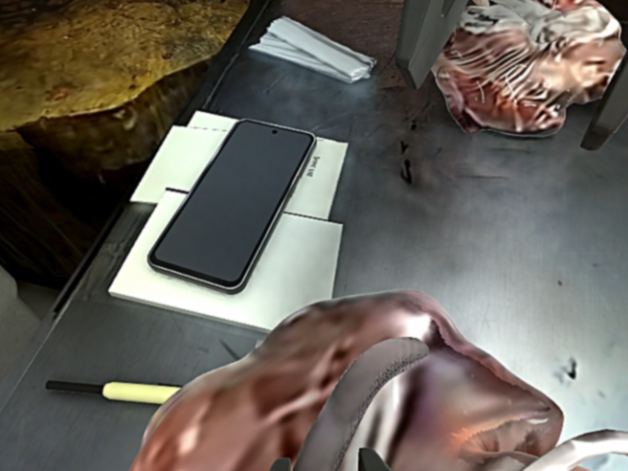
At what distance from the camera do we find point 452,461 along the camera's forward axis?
4.75 inches

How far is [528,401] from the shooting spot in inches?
6.11

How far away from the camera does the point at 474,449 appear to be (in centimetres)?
12.9

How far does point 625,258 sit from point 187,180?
0.346m

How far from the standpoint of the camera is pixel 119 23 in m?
0.583

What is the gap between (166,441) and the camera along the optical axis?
0.462 ft

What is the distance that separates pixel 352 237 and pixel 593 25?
24.7 centimetres

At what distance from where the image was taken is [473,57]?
0.433 meters

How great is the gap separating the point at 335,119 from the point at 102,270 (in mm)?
247

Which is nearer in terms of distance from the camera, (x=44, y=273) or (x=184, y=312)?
(x=184, y=312)

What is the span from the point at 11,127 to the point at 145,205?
193 mm

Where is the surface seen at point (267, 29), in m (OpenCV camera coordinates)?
(-0.052, -0.230, 0.542)

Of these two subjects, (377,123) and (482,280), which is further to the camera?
(377,123)

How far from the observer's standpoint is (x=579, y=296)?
340 millimetres

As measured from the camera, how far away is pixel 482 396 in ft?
0.480

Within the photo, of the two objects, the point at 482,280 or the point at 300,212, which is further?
the point at 300,212

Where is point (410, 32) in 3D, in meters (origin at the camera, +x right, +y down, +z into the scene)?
(0.019, -0.039, 0.095)
